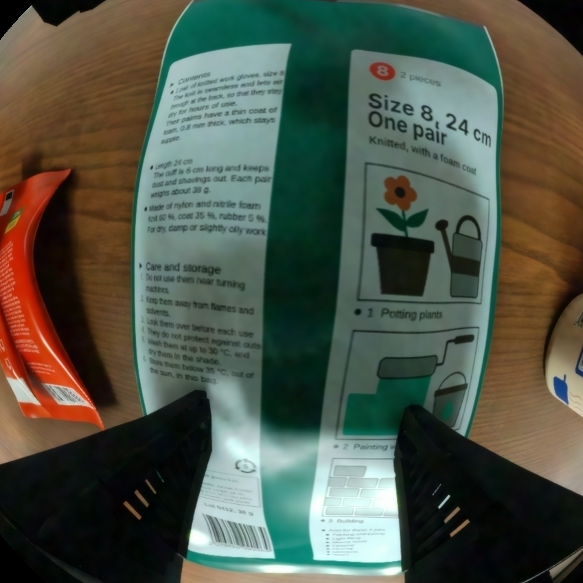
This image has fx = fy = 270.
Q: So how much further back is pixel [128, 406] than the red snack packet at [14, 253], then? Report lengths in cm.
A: Estimated 4.2 centimeters.
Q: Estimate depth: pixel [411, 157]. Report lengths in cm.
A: Maybe 6.9 centimeters.
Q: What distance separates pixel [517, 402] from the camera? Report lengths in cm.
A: About 10.5 centimeters from the camera.
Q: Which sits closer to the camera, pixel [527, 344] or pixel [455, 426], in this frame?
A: Looks like pixel [455, 426].
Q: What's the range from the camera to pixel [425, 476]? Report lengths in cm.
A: Around 6.0 centimeters.
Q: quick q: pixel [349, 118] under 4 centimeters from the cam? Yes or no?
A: No.
